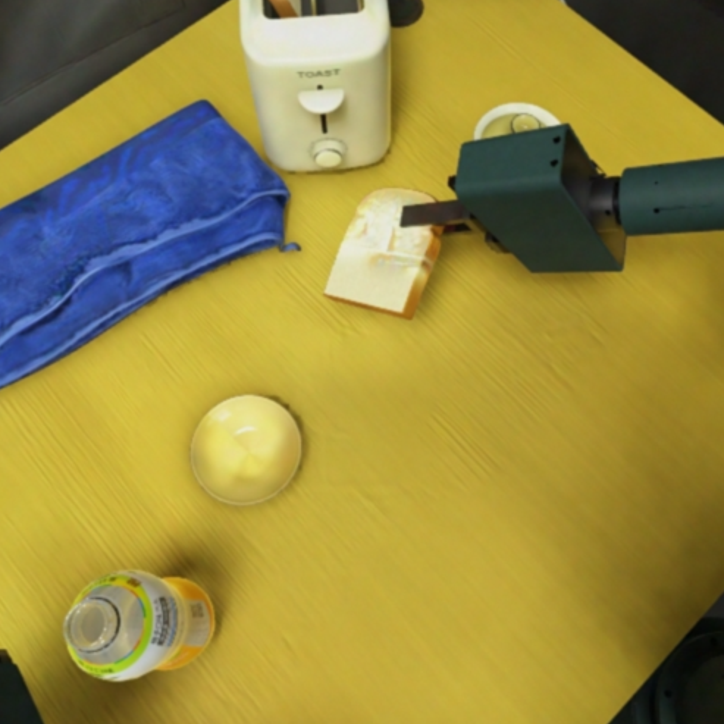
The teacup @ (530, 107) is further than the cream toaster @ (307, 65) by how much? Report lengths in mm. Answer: ~101 mm
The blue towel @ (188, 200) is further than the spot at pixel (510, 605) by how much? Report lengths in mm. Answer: ~97 mm
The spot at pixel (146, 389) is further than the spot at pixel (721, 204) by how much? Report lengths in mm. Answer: ~233 mm
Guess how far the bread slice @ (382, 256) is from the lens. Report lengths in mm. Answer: ~585 mm
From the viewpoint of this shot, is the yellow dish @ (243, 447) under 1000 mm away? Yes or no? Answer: yes
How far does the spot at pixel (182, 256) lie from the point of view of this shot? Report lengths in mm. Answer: ~679 mm
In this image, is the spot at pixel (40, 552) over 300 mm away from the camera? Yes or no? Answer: yes
